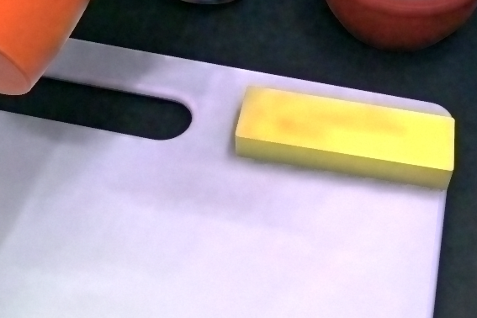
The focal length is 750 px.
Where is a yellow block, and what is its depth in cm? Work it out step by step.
Pixel: (373, 148)
Opposite edges: (238, 119), (454, 154)
Size in pixels = √((454 − 238)² + (154 − 119)²) = 219 px
Physical size ≈ 7.6 cm
Distance from the camera = focal length × physical size / size in pixels = 750 × 7.6 / 219 = 26.0 cm
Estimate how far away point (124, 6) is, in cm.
32.6
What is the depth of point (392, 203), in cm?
26.1
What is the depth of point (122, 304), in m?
0.233
